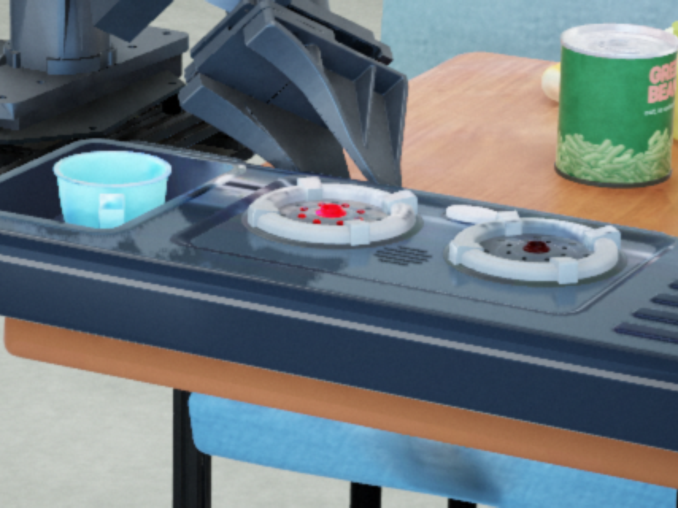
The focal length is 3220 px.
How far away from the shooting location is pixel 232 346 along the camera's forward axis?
5.093 ft

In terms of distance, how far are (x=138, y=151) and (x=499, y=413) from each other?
1.084ft

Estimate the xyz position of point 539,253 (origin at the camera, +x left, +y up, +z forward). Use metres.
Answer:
(-0.098, 0.000, 1.583)

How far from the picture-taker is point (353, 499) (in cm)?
219.2

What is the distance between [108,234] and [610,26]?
1.334 feet

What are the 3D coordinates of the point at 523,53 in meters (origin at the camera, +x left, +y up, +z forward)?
(-0.127, 0.138, 2.213)

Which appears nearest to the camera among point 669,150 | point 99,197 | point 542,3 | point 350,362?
point 350,362

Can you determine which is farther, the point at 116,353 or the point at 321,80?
the point at 321,80

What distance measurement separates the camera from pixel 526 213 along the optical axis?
1.650m

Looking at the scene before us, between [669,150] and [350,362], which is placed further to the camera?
[669,150]

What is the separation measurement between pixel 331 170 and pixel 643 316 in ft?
0.968

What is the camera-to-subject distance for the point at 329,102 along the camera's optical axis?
5.594ft

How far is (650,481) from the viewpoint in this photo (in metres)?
1.486

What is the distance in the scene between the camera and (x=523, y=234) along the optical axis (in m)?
1.619

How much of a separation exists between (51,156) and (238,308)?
22.0 cm

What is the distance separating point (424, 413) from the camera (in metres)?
1.528

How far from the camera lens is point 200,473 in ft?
7.116

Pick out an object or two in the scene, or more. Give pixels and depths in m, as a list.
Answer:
- dark toy stove (634,335): 1.480 m
- green can (596,123): 1.830 m
